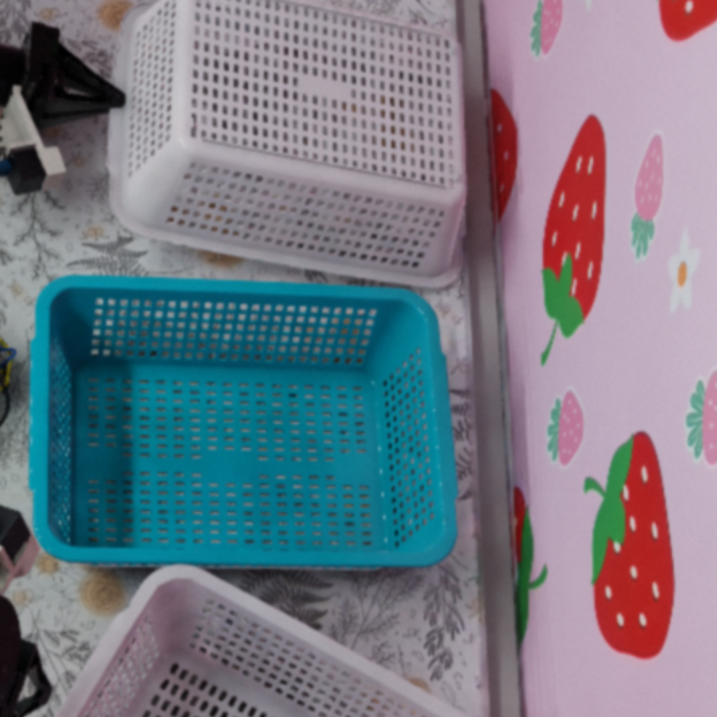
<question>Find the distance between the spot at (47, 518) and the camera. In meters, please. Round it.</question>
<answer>1.5 m</answer>
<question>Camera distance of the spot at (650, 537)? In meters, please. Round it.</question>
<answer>1.4 m</answer>
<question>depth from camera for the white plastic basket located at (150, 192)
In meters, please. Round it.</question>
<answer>1.7 m</answer>
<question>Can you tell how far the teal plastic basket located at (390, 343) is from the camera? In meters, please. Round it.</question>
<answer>1.7 m</answer>
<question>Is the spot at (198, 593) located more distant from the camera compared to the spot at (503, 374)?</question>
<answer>nope</answer>
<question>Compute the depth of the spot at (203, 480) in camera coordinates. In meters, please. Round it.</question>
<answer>1.7 m</answer>
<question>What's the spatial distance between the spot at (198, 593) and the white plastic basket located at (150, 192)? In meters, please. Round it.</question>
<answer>0.4 m</answer>
